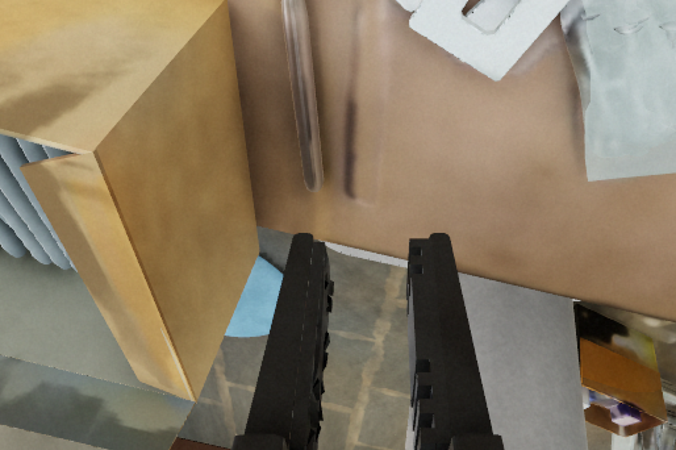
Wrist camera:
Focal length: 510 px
**State whether the white packer near (x=500, y=44) appears left or right of the gripper.**
right

**what's the side-to-side gap from the fingers to pixel (x=412, y=142)
(in meters)**
right 0.013

**Along the line the hand is pointing, how far ahead of the fingertips does the white packer near (x=500, y=44) lie (meters)? Leave out the unit.**
0.074

**Before grasping pixel (x=96, y=48), should you move the gripper right? (yes/no)**
No.

**Along the approach axis only, how far from the fingertips to pixel (x=412, y=142) (meters)? Leave out the unit.**
0.085

**Robot, is pixel (x=412, y=111) under 0.22 m from your finger tips? (yes/no)**
Yes.

**What's the remaining forward stroke to pixel (x=96, y=48) (meters)? Leave out the unit.**
0.056

